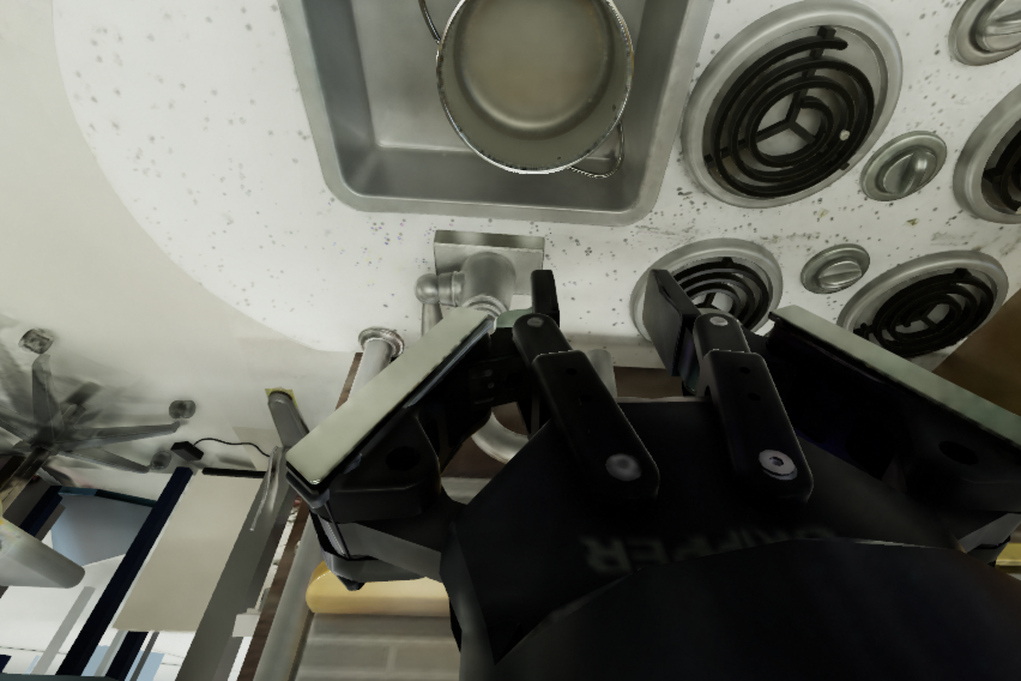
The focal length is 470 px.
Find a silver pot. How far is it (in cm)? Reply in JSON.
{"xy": [544, 68], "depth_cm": 36.1}
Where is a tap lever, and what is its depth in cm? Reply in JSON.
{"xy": [424, 289], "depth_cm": 36.8}
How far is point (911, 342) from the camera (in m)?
0.452
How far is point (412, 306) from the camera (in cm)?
45.0
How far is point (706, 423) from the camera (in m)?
0.095
